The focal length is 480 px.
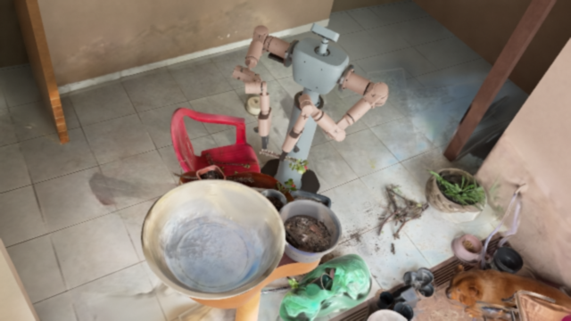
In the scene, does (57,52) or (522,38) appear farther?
(57,52)

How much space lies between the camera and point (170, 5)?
385.1 centimetres

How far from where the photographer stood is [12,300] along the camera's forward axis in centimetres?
200.4

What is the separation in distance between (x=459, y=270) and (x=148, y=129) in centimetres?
246.2

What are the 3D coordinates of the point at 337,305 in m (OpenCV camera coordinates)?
(0.303, 0.841, 2.808)

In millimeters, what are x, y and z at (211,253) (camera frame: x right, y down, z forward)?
(-333, 417, 2166)

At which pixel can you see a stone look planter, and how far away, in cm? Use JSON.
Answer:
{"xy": [449, 196], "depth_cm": 354.3}

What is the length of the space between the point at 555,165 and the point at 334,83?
1.65 meters

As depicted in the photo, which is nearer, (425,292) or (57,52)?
(425,292)

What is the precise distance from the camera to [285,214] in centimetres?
227.1

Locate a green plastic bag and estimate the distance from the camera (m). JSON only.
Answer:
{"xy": [358, 277], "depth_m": 2.810}

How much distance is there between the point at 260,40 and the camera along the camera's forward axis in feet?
9.02

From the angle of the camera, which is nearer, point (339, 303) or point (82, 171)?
point (339, 303)

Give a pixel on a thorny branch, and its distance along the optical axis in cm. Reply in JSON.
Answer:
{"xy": [300, 169], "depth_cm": 252.4}

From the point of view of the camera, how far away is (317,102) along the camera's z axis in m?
2.94

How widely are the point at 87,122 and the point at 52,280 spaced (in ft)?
4.38

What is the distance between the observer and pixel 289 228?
2.26m

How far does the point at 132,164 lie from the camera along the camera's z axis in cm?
348.4

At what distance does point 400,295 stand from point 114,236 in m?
1.83

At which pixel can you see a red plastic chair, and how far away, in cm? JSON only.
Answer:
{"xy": [239, 153], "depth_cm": 316.8}

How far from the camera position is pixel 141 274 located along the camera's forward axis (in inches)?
114.83

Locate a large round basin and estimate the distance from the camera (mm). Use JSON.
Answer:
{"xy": [244, 247], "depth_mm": 2216}
